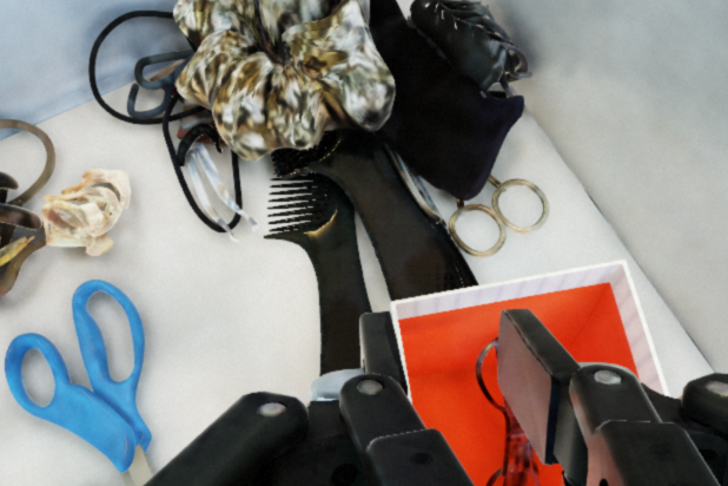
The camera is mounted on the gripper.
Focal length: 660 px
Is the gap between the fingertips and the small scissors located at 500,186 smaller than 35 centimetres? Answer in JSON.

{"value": true}

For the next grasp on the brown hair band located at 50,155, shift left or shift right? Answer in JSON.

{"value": "left"}

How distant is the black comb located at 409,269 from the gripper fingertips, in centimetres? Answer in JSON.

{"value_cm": 13.2}

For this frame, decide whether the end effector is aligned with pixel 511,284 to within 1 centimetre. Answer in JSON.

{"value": false}

